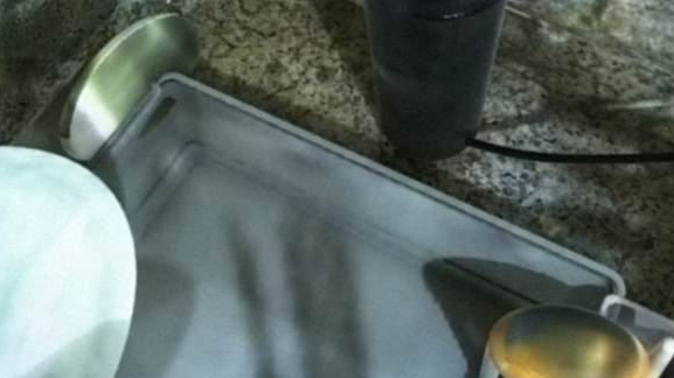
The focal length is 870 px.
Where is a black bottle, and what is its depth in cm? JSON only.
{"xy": [438, 6], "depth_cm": 43.5}
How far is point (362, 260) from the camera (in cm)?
53.7
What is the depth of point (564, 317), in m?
0.419
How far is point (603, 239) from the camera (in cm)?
56.4
